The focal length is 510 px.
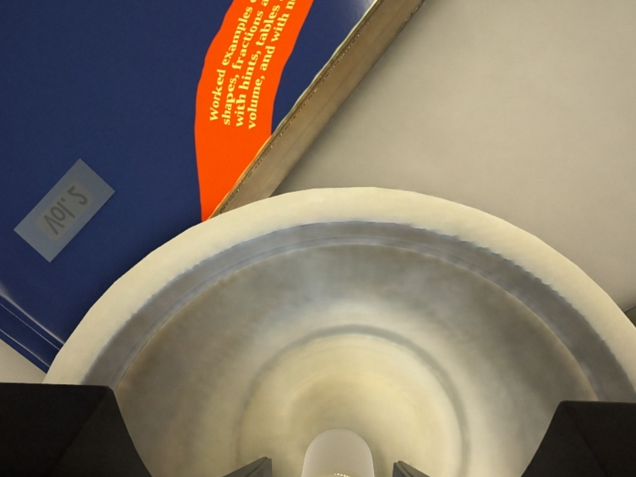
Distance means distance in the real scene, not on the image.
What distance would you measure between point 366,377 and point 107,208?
9.5 centimetres

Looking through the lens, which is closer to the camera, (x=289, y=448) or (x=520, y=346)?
(x=520, y=346)

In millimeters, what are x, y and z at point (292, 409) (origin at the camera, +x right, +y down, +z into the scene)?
(-8, 56, 168)

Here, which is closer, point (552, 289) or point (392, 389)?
point (552, 289)

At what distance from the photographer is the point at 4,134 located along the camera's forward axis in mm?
136

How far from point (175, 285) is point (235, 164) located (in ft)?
0.114

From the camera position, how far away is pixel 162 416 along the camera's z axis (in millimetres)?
152

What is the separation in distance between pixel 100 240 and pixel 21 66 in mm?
50

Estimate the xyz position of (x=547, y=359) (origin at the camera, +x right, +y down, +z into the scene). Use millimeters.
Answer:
(64, 34, 138)

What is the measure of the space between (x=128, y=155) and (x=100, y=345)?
0.161 feet

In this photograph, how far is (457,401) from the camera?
0.541 feet

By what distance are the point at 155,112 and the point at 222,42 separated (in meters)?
0.025

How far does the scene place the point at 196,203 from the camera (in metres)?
0.133

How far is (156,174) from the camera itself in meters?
0.134

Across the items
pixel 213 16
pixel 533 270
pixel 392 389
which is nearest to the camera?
pixel 533 270

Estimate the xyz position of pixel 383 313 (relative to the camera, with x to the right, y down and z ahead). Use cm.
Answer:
(2.2, 2.4, 16.4)

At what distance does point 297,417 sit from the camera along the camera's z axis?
0.167 metres

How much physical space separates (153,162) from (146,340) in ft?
0.148

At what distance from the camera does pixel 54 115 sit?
135 millimetres

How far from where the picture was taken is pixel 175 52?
5.24 inches

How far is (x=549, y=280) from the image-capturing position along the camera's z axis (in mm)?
111

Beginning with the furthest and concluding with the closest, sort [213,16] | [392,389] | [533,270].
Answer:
[392,389]
[213,16]
[533,270]
